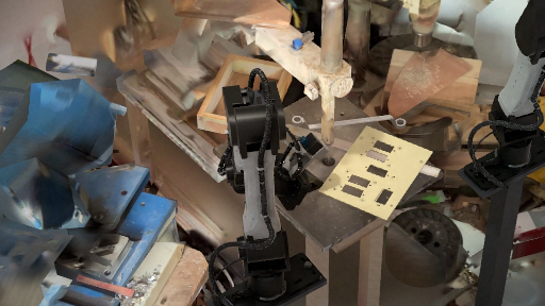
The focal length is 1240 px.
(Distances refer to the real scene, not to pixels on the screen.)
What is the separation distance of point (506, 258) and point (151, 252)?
2.629ft

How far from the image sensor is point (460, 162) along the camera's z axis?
2942mm

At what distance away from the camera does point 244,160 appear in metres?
2.05

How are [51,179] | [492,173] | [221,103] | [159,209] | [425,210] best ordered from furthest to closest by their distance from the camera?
[425,210] > [221,103] > [492,173] > [159,209] > [51,179]

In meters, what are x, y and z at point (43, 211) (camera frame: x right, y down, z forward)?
(-0.389, 0.100, 2.106)

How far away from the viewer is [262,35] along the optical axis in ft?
7.95

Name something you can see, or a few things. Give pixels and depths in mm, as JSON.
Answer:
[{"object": "wooden board", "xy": [457, 89], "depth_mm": 2803}, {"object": "ring spanner", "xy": [366, 120], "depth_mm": 2583}, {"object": "cream panel", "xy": [413, 155], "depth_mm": 2510}, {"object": "dark round disc", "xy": [414, 241], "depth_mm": 2885}, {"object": "blue machine", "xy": [109, 239], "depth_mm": 2206}, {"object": "terracotta sheet", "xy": [431, 72], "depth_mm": 2837}]

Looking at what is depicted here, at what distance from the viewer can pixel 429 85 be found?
2.81m

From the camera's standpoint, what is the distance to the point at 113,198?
2215 millimetres

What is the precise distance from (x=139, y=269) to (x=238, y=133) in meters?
0.46

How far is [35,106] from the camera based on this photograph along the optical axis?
2079 millimetres

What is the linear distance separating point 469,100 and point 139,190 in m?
0.88

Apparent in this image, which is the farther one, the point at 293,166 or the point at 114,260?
the point at 293,166

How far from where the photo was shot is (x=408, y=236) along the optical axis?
289.6 centimetres

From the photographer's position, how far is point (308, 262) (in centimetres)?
228.9

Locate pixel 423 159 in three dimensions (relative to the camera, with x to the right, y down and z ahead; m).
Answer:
(0.303, 0.014, 2.501)

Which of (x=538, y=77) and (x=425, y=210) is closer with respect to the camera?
(x=538, y=77)

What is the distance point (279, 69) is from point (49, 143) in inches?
30.23
